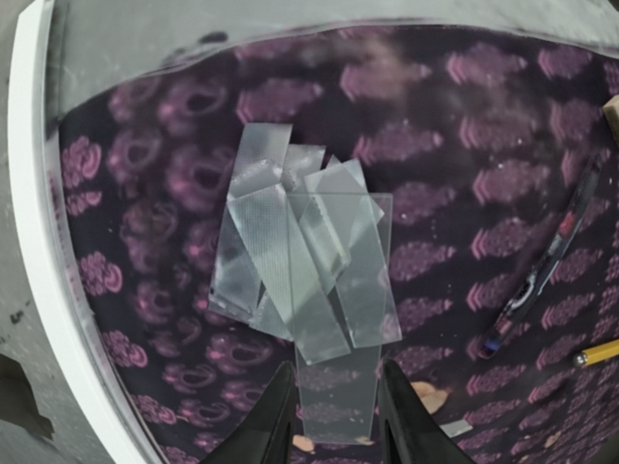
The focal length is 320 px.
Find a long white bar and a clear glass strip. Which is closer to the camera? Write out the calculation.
Long white bar: pixel (31, 43), depth: about 13.2 cm
Clear glass strip: pixel (337, 329), depth: about 8.9 cm
Compare the depths: 8.9 < 13.2
Answer: clear glass strip
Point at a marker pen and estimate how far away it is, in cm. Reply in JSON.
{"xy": [559, 241], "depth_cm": 14.3}
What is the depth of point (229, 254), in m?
0.153
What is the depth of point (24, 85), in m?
0.137
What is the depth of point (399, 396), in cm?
7.2
